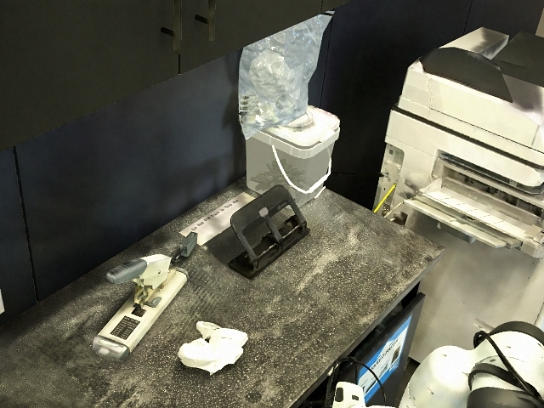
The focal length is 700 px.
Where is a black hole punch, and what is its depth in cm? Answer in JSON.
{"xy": [280, 198], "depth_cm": 189.4}
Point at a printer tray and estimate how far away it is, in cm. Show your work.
Pixel: (428, 211)
Edge pixels: (407, 200), (502, 246)
Span in pixels = √((502 - 407)² + (246 - 200)²) = 106 px
Physical span ≈ 29.1 cm
Depth = focal length · physical span / span in pixels = 700 · 29.1 / 106 = 192.2 cm
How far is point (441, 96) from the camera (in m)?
2.142
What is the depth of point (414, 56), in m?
2.825
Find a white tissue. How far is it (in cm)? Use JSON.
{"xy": [188, 355], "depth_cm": 147.5}
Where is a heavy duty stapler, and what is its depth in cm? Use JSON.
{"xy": [155, 272], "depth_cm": 162.5}
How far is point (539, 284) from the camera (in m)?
2.210
